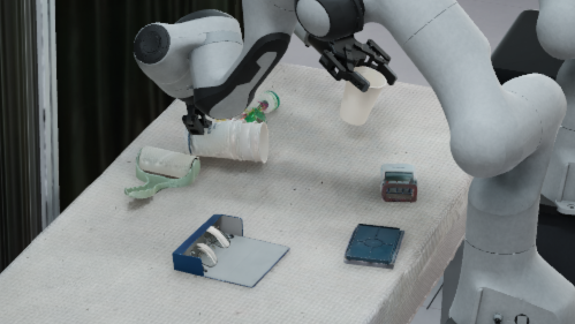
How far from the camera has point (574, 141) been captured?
397.3cm

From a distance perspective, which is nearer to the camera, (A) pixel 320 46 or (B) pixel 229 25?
(B) pixel 229 25

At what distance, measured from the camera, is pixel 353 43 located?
4.238 m

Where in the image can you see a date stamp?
[403,182]

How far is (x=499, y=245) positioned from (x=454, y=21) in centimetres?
35.2

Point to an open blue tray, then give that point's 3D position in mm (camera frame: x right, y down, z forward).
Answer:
(247, 258), at (-67, 160, 3809)

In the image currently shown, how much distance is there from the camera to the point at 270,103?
14.262 ft

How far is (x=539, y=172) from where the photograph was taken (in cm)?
352.9

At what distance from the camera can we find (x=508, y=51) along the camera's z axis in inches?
206.97

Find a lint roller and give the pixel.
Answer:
(174,159)

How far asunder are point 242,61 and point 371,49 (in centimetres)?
55.8

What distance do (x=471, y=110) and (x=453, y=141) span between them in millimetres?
54

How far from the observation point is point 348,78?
416.9 cm

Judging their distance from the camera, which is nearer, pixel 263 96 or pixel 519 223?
pixel 519 223

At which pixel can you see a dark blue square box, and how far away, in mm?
(362,240), 3865 mm

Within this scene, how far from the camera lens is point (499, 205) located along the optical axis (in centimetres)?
351.0

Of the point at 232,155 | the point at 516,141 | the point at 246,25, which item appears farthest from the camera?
the point at 232,155

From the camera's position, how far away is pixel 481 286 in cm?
355.5

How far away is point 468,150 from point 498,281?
0.256 metres

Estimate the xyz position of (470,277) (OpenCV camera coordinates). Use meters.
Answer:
(0.284, 0.179, 3.575)

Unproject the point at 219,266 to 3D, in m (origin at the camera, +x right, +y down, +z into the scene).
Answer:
(-0.111, 0.172, 3.780)
